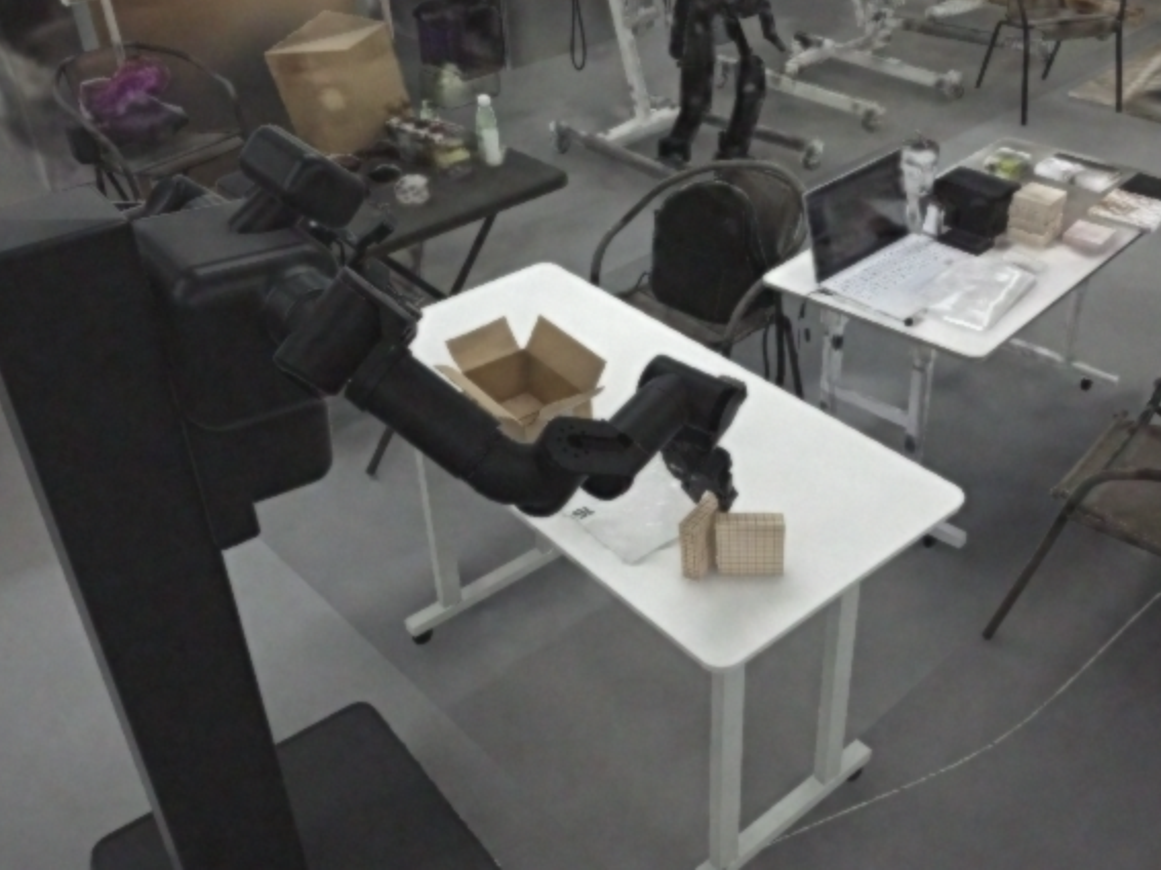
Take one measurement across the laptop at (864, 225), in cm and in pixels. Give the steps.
Real size: about 33.6 cm
Endpoints: (831, 180), (916, 293)
Apparent size = sqrt((916 - 831)^2 + (293 - 180)^2) = 141 px
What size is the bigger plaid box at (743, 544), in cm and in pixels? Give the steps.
Real size: about 10.3 cm
Endpoints: (715, 544), (783, 544)
Apparent size = 783 - 715 = 68 px
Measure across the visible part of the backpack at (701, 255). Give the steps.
Real size: about 37.6 cm
Endpoints: (670, 307), (741, 191)
Apparent size = sqrt((741 - 670)^2 + (307 - 191)^2) = 136 px
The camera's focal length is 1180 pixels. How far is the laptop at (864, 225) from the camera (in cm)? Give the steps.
Depth = focal length * real size / apparent size = 1180 * 33.6 / 141 = 281.2 cm
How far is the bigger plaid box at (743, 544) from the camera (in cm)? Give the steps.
Depth = focal length * real size / apparent size = 1180 * 10.3 / 68 = 178.7 cm
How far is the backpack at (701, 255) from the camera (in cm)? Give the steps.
Depth = focal length * real size / apparent size = 1180 * 37.6 / 136 = 326.2 cm
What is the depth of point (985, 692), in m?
2.65
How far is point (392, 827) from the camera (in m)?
2.11
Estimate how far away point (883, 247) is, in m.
2.98
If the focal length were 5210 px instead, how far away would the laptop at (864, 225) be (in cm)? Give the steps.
Depth = focal length * real size / apparent size = 5210 * 33.6 / 141 = 1241.5 cm
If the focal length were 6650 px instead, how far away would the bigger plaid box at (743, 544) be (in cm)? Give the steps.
Depth = focal length * real size / apparent size = 6650 * 10.3 / 68 = 1007.3 cm
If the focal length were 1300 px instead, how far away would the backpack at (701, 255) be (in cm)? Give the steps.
Depth = focal length * real size / apparent size = 1300 * 37.6 / 136 = 359.4 cm
